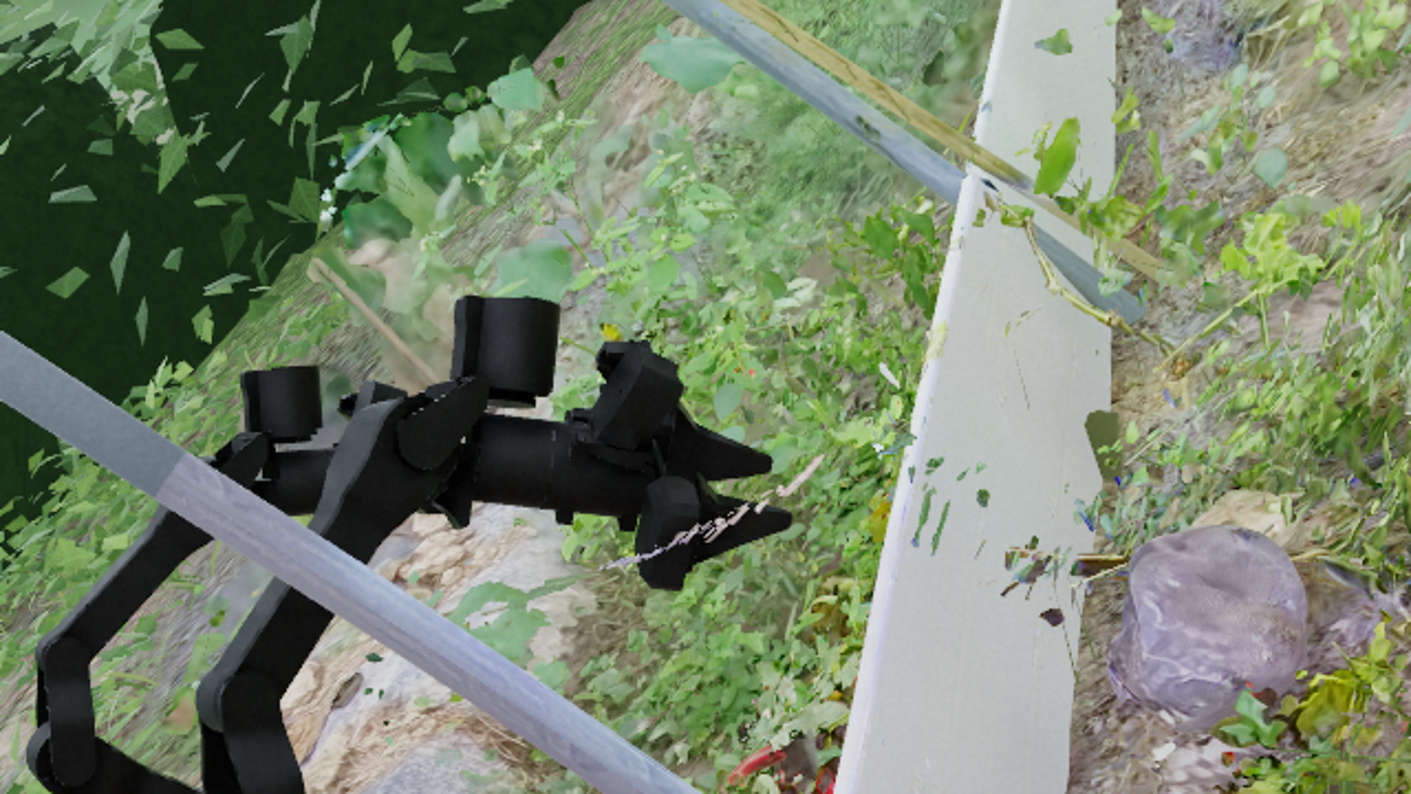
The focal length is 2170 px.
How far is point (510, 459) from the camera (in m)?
1.347
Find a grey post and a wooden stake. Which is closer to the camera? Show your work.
Grey post: at (578, 753), depth ≈ 118.9 cm
Wooden stake: at (819, 49), depth ≈ 199.9 cm
Compare the depths: 118.9 < 199.9
Answer: grey post
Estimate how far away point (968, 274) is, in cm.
189.4
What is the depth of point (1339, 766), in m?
1.272
